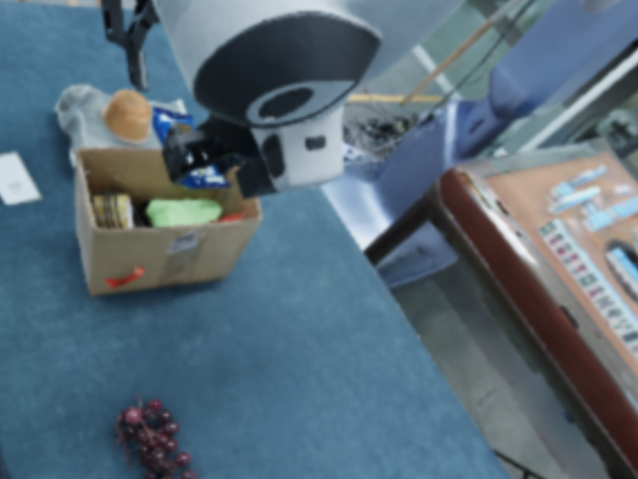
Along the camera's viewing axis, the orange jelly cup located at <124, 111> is sixty-six centimetres out.
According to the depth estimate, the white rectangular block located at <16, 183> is fifty-nine centimetres from the camera.
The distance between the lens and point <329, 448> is sixty-one centimetres.
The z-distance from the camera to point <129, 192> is sixty centimetres.
